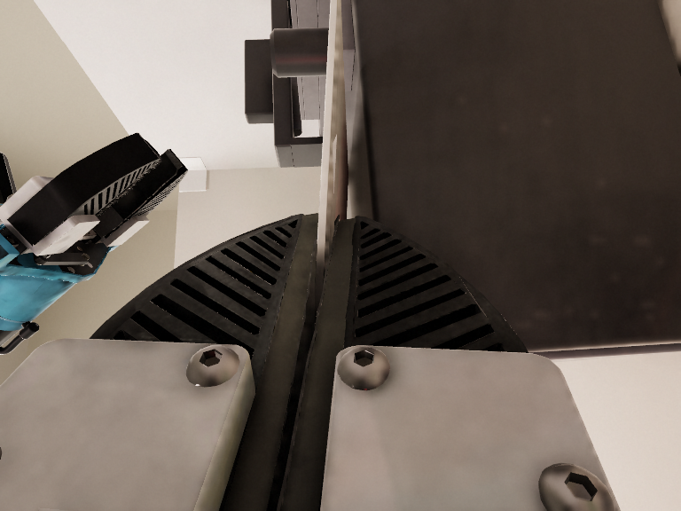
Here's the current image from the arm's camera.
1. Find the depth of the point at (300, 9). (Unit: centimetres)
About 21.5 cm
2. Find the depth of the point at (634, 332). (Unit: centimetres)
About 14.9 cm
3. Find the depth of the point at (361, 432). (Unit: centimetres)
About 5.3 cm
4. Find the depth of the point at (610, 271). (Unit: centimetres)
About 15.4 cm
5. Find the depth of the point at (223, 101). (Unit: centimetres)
About 66.0 cm
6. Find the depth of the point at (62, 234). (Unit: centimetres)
About 26.9 cm
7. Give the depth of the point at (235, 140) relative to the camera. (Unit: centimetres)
About 75.4 cm
